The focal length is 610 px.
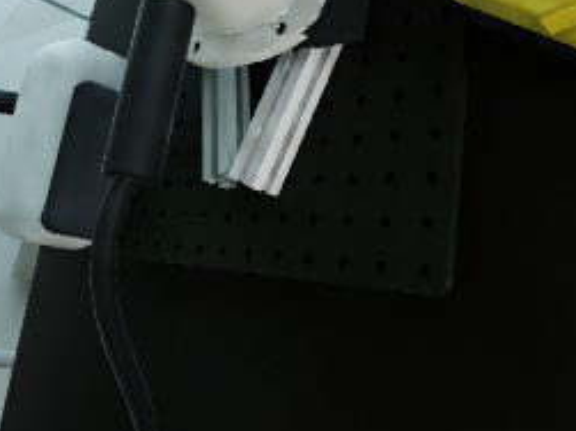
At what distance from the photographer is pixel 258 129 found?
387mm

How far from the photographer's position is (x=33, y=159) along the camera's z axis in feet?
1.584

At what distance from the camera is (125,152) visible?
0.330m

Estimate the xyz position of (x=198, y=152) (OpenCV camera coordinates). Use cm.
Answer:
(-7.1, -5.0, 46.3)

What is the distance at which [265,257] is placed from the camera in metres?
0.397

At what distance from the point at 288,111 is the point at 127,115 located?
100 mm

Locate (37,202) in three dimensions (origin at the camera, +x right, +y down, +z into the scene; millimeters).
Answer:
(-201, -12, 478)

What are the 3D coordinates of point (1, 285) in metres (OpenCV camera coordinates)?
(-0.786, 0.184, 1.644)

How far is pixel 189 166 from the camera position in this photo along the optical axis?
467 millimetres

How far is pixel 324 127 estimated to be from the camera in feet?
1.261

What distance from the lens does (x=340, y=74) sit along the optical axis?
0.384m

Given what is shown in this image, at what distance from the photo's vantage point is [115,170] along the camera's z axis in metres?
0.330

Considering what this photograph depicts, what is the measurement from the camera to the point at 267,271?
1.291 ft
